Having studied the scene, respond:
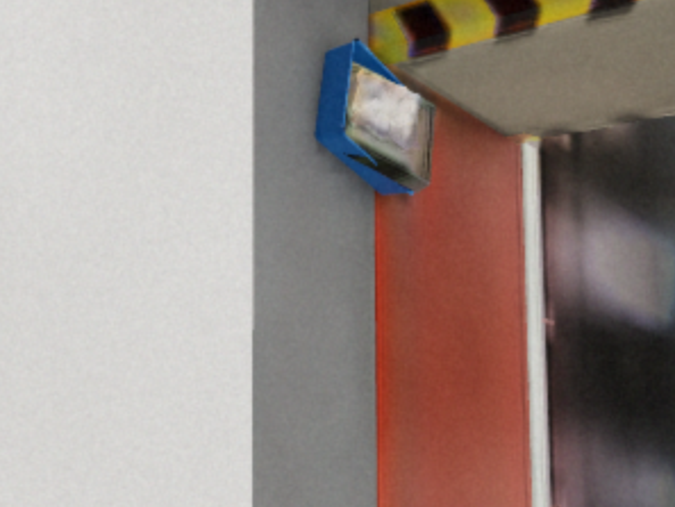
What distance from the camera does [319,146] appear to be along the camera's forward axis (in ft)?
6.645

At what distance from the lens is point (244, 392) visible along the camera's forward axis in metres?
0.421

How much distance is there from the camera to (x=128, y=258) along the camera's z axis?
1.217ft

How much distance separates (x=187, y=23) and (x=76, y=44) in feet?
0.216

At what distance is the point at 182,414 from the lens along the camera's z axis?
0.387 meters

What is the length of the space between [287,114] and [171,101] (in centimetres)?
155.2

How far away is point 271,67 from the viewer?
6.277 feet

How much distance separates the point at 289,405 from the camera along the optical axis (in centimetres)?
184.1

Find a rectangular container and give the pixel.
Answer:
[385, 151]

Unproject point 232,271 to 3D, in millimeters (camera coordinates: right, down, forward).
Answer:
(-43, 8, 423)

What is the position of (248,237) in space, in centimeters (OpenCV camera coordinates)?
(-3.7, -0.7, 43.5)

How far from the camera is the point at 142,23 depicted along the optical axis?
0.392 m

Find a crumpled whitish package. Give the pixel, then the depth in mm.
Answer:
(398, 103), 2076 mm

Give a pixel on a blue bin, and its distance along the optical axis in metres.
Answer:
(335, 114), 1.991 metres

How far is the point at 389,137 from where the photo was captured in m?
2.061
